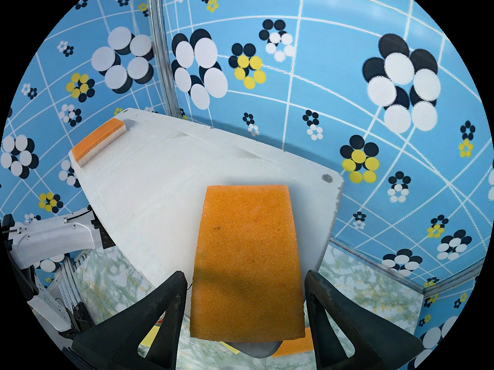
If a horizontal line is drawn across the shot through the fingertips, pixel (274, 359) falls below it.
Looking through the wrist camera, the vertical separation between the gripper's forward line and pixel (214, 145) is 5.6 cm up.
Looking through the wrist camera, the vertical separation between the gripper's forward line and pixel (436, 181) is 2.1 cm up.
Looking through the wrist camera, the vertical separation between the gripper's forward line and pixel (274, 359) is 40.7 cm down.
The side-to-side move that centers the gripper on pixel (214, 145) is 4.2 cm left.
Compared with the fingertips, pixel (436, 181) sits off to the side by 38.8 cm right.
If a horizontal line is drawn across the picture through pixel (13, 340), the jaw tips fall above it.
